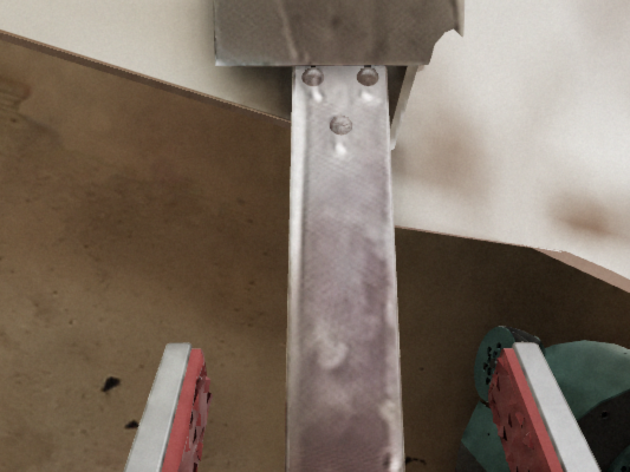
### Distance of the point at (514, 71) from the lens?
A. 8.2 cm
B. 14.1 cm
B.

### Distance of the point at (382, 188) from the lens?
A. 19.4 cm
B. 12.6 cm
B.

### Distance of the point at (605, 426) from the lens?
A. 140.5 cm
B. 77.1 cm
B.

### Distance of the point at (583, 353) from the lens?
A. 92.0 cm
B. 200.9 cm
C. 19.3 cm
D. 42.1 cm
A.

